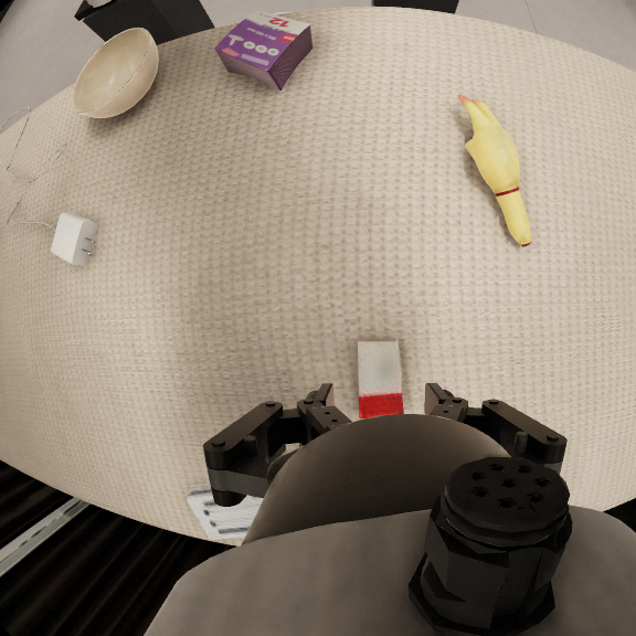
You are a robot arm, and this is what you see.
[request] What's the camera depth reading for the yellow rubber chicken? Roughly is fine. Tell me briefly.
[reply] Roughly 9 inches.
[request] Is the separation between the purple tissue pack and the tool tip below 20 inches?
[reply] Yes
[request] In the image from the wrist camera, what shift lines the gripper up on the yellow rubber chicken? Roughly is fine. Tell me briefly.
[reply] Roughly 4 inches right and 7 inches up.
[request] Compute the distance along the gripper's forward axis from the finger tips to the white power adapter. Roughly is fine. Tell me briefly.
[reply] 2 inches from the fingertips.
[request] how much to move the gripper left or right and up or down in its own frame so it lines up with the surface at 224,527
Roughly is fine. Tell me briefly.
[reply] You'd move 6 inches left and 7 inches down.
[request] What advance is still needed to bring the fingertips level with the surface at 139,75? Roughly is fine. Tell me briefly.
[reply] It's 1 inch.
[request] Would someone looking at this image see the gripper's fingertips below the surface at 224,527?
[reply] No.
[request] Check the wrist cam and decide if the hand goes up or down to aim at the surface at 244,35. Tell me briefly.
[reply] Up.
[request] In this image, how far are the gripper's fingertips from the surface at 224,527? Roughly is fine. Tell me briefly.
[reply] 9 inches, roughly.
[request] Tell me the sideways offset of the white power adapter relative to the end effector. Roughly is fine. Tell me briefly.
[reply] 12 inches left or so.
